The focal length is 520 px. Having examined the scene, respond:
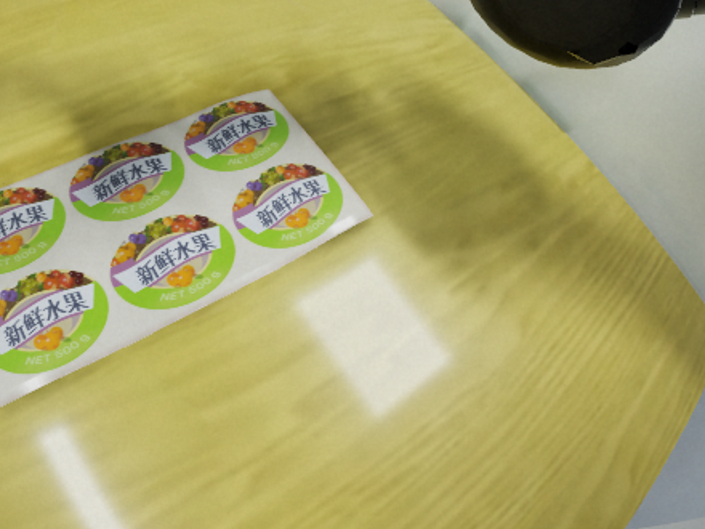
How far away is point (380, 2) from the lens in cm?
41.9

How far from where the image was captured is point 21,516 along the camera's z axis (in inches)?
6.79

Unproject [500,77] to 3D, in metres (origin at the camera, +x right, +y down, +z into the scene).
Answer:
(0.131, -0.158, 0.419)

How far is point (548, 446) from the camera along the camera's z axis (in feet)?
0.89

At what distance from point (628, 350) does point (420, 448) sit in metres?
0.17

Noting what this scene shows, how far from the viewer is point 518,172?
36.5cm

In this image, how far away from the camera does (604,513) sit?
0.26 meters

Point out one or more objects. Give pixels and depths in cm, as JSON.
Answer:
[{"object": "fruit sticker sheet", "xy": [205, 228], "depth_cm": 26.3}]

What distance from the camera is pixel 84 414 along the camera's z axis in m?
0.20

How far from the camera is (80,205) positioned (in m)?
0.24

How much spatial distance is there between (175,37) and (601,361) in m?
0.36

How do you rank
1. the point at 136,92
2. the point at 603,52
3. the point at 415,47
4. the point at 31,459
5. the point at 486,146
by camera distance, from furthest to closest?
the point at 415,47
the point at 486,146
the point at 136,92
the point at 31,459
the point at 603,52

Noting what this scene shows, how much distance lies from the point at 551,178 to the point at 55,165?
0.34 meters

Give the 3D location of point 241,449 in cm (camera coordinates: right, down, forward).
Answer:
(-4.8, 8.4, 22.1)

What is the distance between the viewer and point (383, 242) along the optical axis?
0.30m

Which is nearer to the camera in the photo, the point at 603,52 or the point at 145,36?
the point at 603,52

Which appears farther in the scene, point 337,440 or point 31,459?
point 337,440

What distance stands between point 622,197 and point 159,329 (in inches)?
14.44
